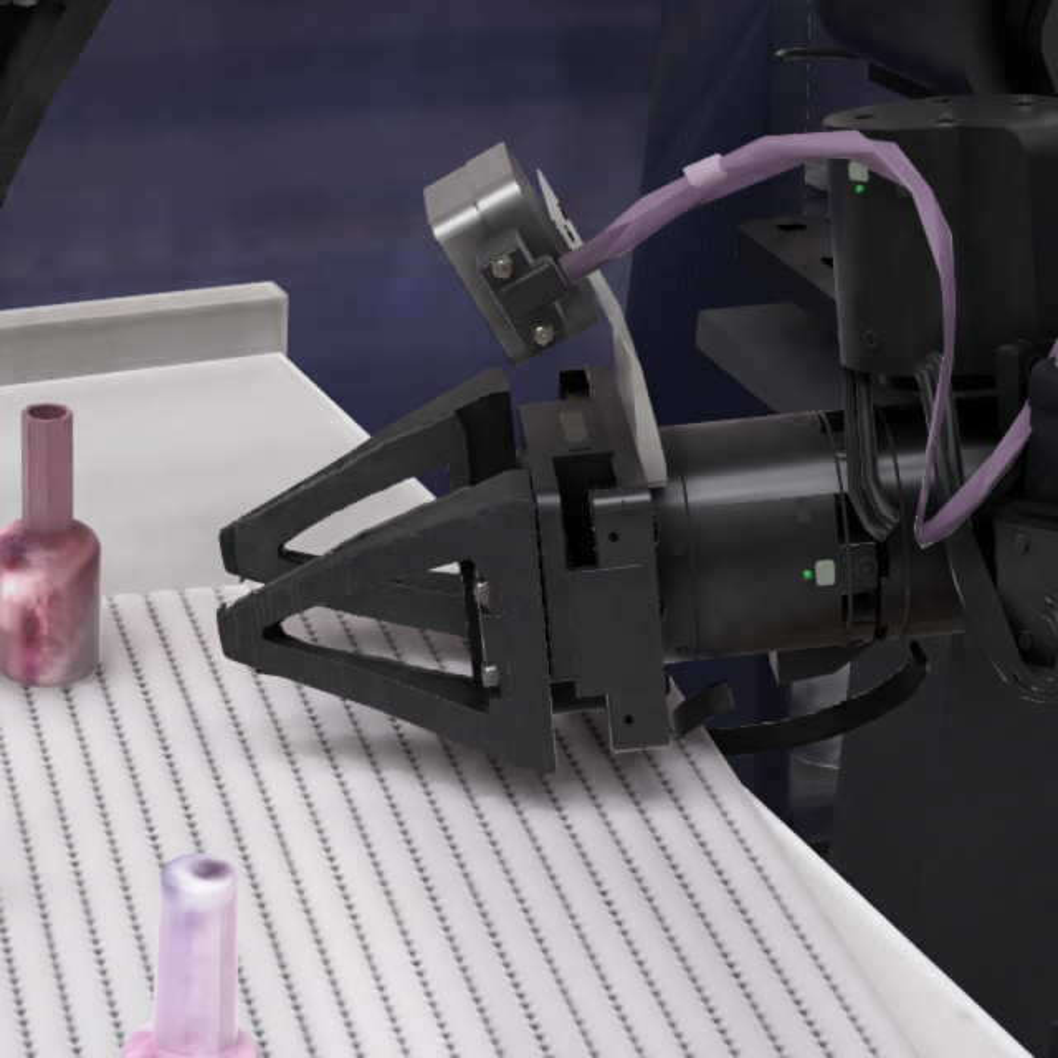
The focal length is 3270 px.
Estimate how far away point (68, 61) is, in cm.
72.9
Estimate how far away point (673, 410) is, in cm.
127.6
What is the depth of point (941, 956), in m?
1.01
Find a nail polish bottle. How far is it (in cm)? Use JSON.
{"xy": [48, 564], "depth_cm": 79.0}
